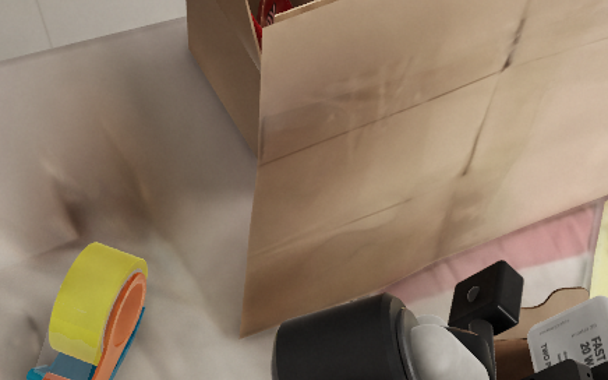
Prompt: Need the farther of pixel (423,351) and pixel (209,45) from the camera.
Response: pixel (209,45)

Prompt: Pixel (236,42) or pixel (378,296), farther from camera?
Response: pixel (236,42)

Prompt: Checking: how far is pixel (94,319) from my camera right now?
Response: roughly 80 centimetres

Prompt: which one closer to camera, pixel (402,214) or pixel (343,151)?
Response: pixel (343,151)

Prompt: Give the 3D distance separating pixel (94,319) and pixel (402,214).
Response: roughly 28 centimetres

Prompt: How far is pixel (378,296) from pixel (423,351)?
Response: roughly 3 centimetres

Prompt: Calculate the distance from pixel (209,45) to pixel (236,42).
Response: roughly 9 centimetres

